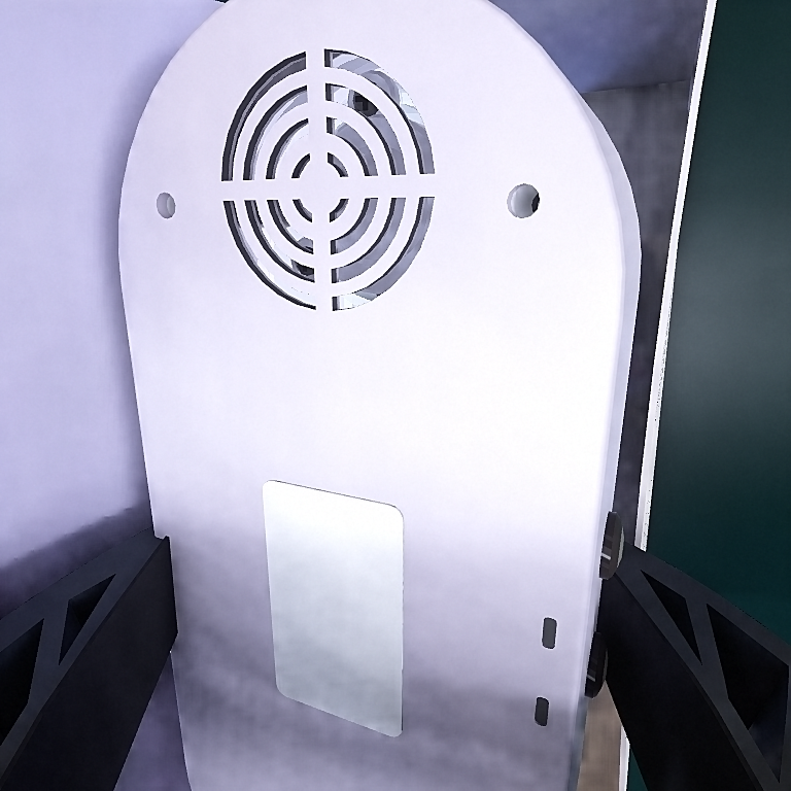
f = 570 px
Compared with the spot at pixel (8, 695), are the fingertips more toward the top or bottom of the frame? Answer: Top.
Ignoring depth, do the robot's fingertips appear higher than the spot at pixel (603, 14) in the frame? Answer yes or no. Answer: No.
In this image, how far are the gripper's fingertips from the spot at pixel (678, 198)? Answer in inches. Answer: 3.0 inches.
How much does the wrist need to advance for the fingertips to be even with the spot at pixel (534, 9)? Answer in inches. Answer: 2.0 inches.
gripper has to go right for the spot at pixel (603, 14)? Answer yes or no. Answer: Yes.
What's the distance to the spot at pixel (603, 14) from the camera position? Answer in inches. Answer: 4.3 inches.
